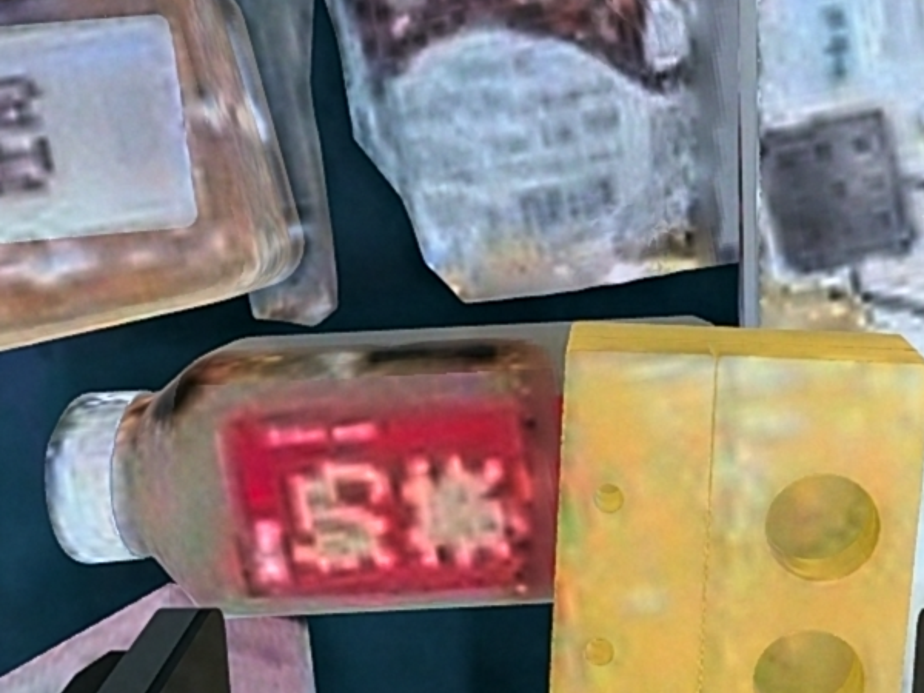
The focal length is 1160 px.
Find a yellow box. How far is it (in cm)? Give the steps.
Position in the image: (698, 615)
Edges: (554, 593), (910, 610)
Apparent size = sqrt((910 - 554)^2 + (610 - 593)^2) = 356 px
True size: about 6.8 cm
Distance = focal length * true size / apparent size = 1160 * 6.8 / 356 = 22.2 cm
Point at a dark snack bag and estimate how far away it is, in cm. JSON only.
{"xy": [518, 136], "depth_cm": 27.3}
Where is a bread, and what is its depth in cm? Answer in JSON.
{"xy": [108, 157], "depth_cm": 24.6}
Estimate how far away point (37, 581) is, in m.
0.314
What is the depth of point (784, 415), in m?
0.216
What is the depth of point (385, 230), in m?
0.302
